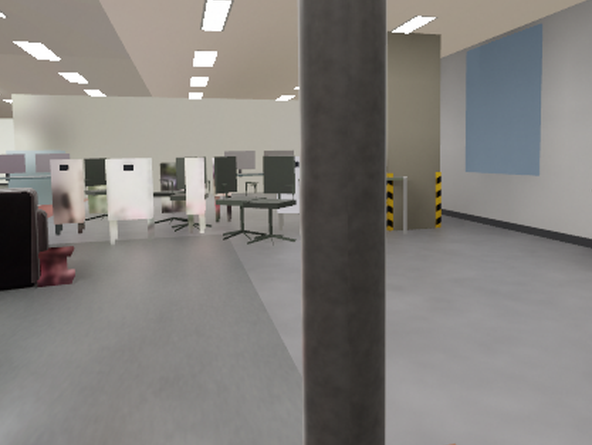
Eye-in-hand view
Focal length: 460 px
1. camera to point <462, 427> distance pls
1791 mm.
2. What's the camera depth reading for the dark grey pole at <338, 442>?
96 mm.
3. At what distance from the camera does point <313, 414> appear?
99 mm.
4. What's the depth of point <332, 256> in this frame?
91 mm.
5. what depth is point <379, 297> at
95 mm.
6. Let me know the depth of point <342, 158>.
87 mm.
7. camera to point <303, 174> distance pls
94 mm.
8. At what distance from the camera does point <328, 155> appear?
88 mm.
